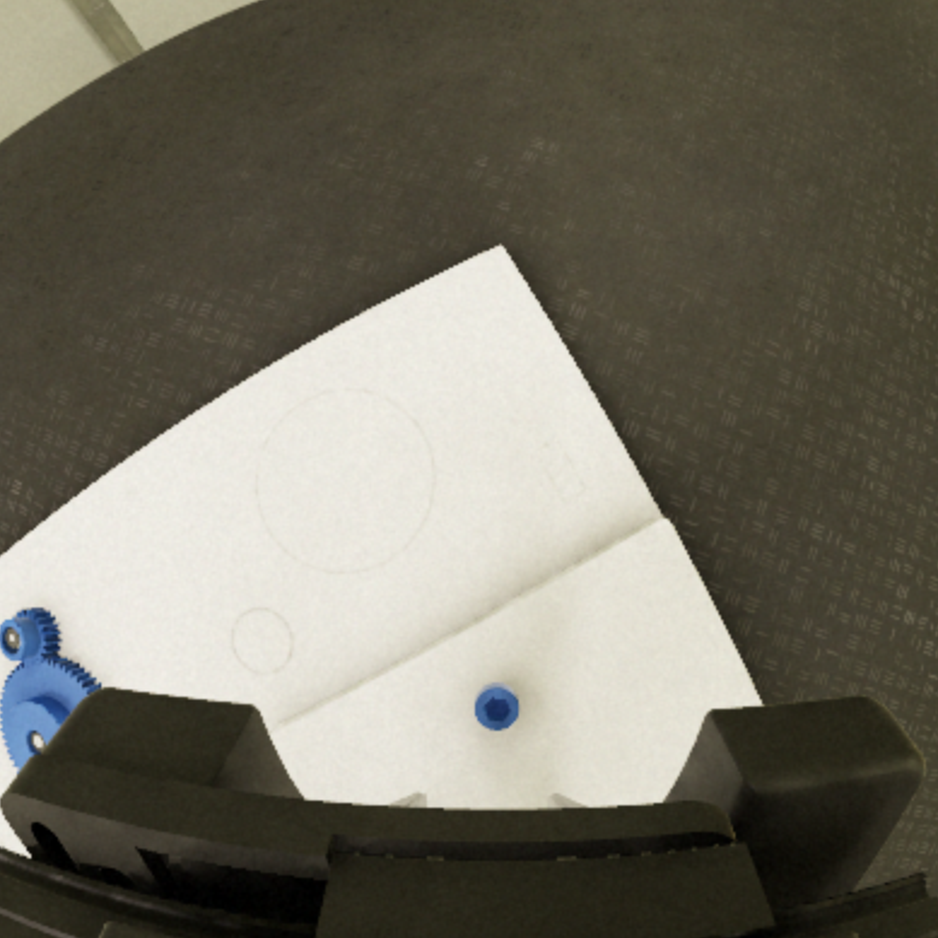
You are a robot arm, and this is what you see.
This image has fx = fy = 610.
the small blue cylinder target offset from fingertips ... right 0.001 m / up 0.012 m / forward 0.030 m
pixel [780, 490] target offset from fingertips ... right 0.108 m / up 0.056 m / forward 0.088 m
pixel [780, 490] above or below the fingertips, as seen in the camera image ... above
